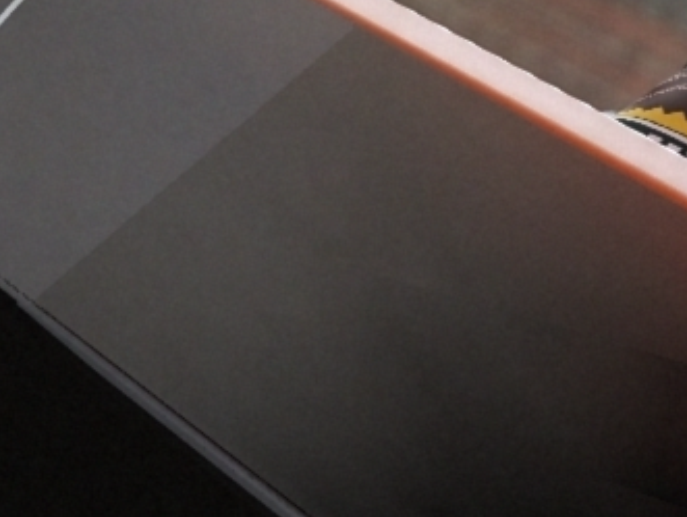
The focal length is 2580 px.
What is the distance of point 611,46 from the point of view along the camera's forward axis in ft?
3.570

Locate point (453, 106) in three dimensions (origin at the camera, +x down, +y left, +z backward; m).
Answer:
(-0.027, -0.020, -0.464)

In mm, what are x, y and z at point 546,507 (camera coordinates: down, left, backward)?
(45, -37, -462)

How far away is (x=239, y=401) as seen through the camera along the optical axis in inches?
20.96

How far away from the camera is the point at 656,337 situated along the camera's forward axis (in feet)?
1.420

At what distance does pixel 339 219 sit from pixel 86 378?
100 millimetres

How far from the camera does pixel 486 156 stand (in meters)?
0.459

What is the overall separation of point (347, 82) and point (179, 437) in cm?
10.2

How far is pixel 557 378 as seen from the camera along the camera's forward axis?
0.454 m

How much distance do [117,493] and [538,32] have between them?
58.1 cm

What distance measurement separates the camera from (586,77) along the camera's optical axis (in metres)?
1.086

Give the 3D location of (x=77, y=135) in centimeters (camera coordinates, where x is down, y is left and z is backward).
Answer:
(-2.7, 5.8, -56.5)

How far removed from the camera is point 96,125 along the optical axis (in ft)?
1.831

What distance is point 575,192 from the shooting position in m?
0.443

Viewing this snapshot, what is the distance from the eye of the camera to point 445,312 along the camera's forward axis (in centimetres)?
47.6
